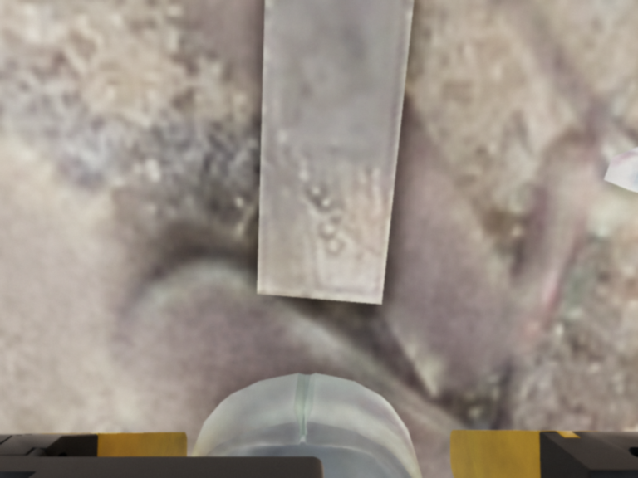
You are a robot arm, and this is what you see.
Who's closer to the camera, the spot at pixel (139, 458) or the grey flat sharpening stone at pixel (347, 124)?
The spot at pixel (139, 458).
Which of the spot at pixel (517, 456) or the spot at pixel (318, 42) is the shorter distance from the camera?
The spot at pixel (517, 456).
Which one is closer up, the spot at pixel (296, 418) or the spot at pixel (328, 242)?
The spot at pixel (296, 418).
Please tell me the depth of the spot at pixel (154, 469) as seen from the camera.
Roughly 0.069m.
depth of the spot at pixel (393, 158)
Roughly 0.143m.
